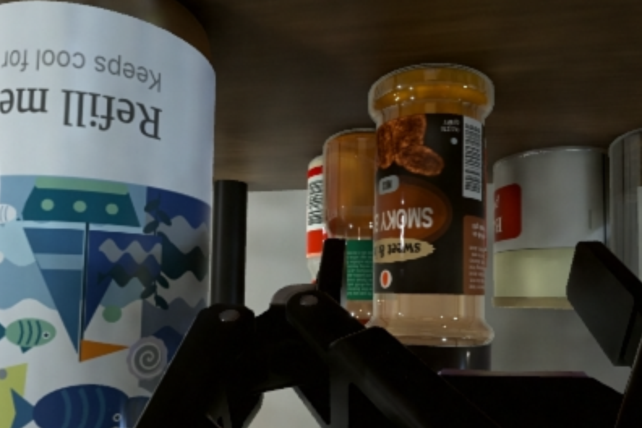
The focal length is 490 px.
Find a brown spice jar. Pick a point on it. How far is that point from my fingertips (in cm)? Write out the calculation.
Where the fingertips would meet: pixel (453, 252), depth ≈ 17.0 cm
Brown spice jar: pixel (409, 206), depth ≈ 20.1 cm
Ahead = object depth − fingertip depth = 20.1 − 17.0 = 3.1 cm
Right of the fingertips ≈ -1.1 cm
Down from the fingertips ≈ -2.0 cm
Distance = √(ahead² + right² + down²) = √(3.1² + (-1.1)² + (-2.0)²) = 3.8 cm
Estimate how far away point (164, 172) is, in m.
0.15
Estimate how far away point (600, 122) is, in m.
0.27
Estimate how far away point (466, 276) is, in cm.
19.9
